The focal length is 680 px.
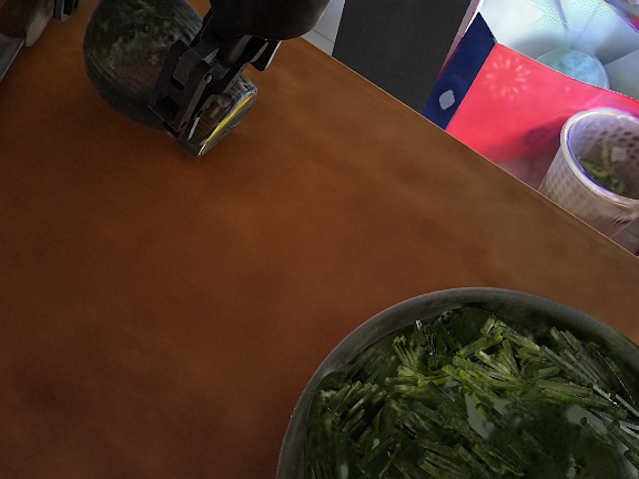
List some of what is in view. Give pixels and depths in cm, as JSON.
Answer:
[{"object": "green stalk", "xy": [513, 379], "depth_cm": 35.7}]

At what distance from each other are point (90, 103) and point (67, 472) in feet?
0.930

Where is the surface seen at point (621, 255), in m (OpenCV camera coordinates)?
(0.235, 0.013, 0.540)

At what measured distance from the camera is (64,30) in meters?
0.566

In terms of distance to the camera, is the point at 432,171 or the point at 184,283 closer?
the point at 184,283

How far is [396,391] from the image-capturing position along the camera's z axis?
35.6 cm

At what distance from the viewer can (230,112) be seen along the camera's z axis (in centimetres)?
47.6

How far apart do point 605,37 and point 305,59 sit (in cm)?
129.4

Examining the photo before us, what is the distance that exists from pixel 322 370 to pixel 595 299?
9.98 inches

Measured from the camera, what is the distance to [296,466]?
336 mm

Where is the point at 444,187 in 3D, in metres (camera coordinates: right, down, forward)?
(0.099, -0.041, 0.546)

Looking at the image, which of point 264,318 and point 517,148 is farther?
point 517,148

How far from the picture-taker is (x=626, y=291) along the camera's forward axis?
523mm

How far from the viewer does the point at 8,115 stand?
1.676ft

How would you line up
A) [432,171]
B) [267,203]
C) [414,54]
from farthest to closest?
1. [414,54]
2. [432,171]
3. [267,203]

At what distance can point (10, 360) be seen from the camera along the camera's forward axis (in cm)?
41.5

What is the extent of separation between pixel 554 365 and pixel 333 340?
0.144 meters

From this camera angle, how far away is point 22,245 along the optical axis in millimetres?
457
